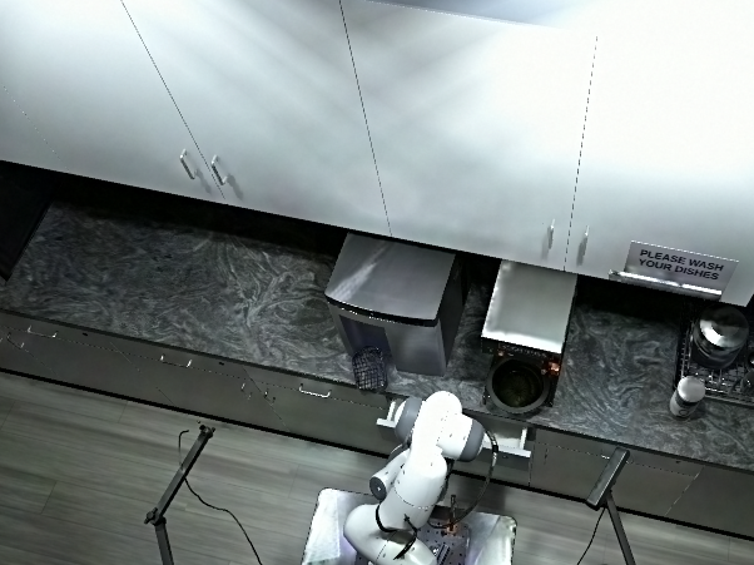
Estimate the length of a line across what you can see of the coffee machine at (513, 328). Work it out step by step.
True size: about 22.8 cm
Edges: (484, 322), (567, 340)
Size in the image = sqrt((567 - 484)^2 + (340 - 322)^2) = 85 px
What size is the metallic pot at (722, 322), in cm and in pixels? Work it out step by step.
True size: about 20.8 cm
Edges: (703, 367), (733, 307)
Size in the image = sqrt((733 - 703)^2 + (367 - 307)^2) = 67 px
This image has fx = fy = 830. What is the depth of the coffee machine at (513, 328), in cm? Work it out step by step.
Distance = focal length * true size / size in the image = 830 * 22.8 / 85 = 222.6 cm
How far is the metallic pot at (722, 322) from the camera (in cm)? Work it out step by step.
Distance = focal length * true size / size in the image = 830 * 20.8 / 67 = 257.7 cm
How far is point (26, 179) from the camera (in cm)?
274.3
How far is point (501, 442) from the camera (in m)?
2.668
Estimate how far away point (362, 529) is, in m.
1.996
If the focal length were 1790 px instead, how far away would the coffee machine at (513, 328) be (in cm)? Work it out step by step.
Distance = focal length * true size / size in the image = 1790 * 22.8 / 85 = 480.1 cm
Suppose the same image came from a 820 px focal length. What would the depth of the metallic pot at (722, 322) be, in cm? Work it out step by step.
Distance = focal length * true size / size in the image = 820 * 20.8 / 67 = 254.6 cm
